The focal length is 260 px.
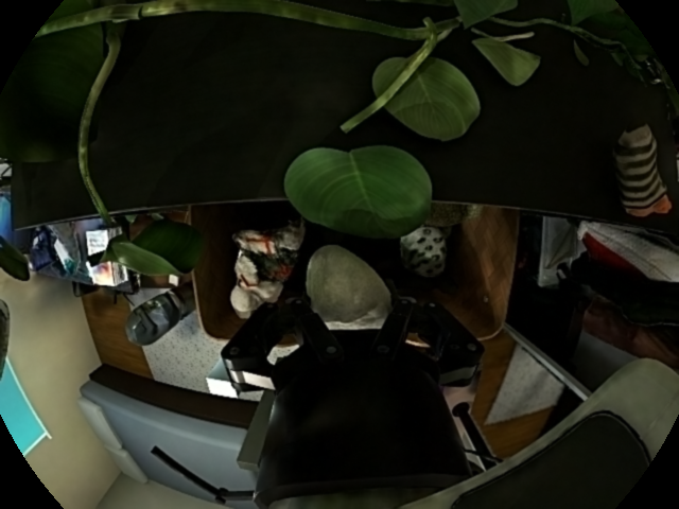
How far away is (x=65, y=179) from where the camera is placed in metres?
0.15

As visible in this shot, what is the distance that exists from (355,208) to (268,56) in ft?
0.42

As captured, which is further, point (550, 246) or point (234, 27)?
point (550, 246)

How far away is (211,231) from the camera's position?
0.25 m

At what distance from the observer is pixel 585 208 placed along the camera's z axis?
0.515 feet

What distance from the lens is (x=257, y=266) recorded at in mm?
252

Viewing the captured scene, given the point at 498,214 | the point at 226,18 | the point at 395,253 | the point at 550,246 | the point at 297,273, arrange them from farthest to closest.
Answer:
1. the point at 550,246
2. the point at 395,253
3. the point at 297,273
4. the point at 498,214
5. the point at 226,18

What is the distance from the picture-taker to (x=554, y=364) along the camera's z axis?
82.9 centimetres

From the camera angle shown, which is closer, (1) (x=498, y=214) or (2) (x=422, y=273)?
(1) (x=498, y=214)

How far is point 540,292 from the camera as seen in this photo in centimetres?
136.9

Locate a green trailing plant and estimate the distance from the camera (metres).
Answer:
(411,88), 0.133 metres

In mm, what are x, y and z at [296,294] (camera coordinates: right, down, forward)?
(-63, 59, 375)

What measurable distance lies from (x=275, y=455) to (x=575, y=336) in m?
1.99

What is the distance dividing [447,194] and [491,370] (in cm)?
168.2

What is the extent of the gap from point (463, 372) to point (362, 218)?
113 mm

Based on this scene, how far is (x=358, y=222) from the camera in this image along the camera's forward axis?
0.17 m

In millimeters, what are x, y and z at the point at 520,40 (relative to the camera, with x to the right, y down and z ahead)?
(159, -188, 131)

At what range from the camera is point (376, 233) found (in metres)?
0.19
